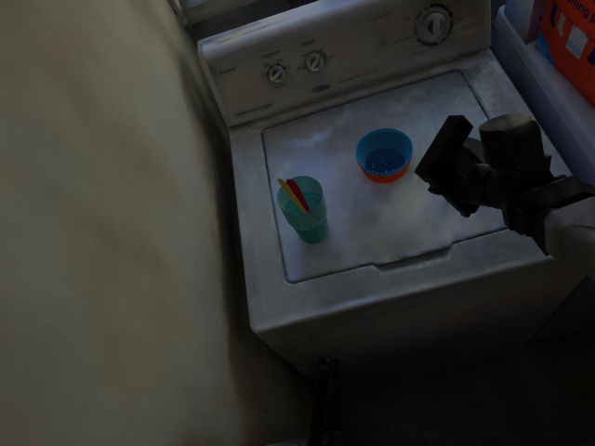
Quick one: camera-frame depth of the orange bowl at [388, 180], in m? 0.899
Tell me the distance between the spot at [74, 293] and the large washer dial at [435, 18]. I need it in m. 0.912
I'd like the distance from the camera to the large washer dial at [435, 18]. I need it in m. 0.947
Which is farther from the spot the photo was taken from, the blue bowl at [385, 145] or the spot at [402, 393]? spot at [402, 393]
